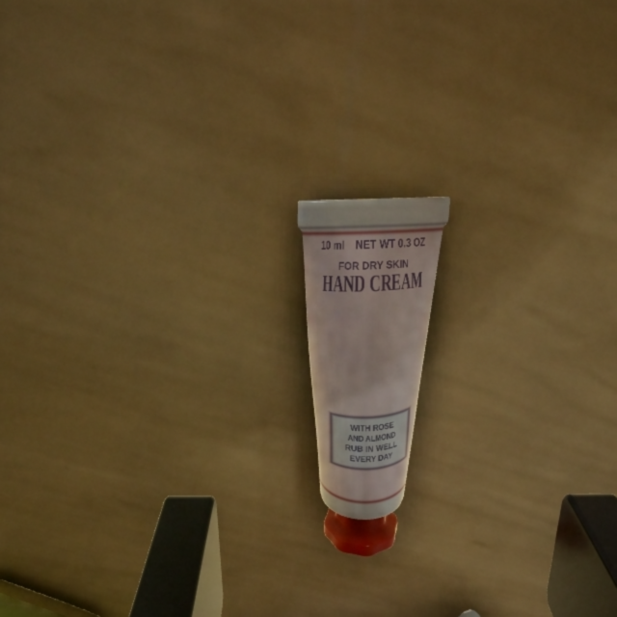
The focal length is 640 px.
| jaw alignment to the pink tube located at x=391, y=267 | Right: 0 centimetres, then up: 3 centimetres. |
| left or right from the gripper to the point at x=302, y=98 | Left. |
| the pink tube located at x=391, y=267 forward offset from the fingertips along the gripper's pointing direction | 4 centimetres. |
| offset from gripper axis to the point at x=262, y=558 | Left: 2 centimetres, then down: 6 centimetres. |
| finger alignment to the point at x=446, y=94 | Right: 1 centimetre, then up: 6 centimetres. |
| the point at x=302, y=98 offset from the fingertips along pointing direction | 4 centimetres. |
